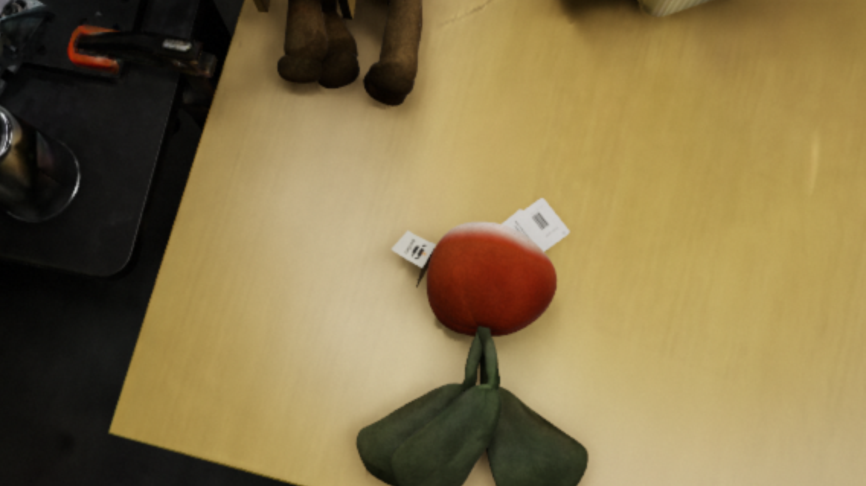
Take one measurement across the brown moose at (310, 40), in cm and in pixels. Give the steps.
Real span ≈ 5.0 cm
Opposite edges: (285, 40), (355, 40)
Span in the image = 355 - 285 = 70 px
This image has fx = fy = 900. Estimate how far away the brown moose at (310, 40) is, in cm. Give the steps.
Depth = focal length × real span / span in the image = 900 × 5.0 / 70 = 64.3 cm
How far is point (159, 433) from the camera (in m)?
0.620
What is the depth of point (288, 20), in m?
0.622
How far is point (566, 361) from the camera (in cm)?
61.3
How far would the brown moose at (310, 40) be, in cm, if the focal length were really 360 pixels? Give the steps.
Depth = focal length × real span / span in the image = 360 × 5.0 / 70 = 25.7 cm
